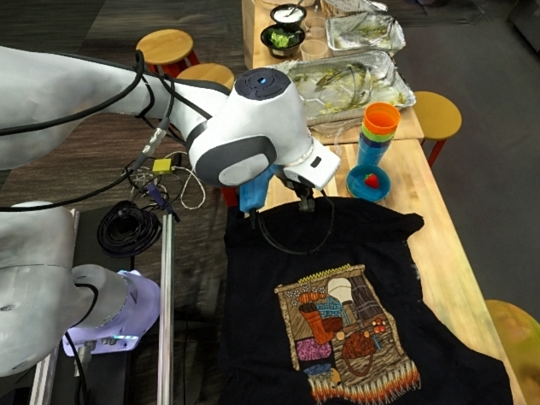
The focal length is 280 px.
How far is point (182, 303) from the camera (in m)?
1.582
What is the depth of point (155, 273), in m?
1.663
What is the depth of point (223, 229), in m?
1.818
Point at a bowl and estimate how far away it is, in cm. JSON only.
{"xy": [360, 190], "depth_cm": 83.0}
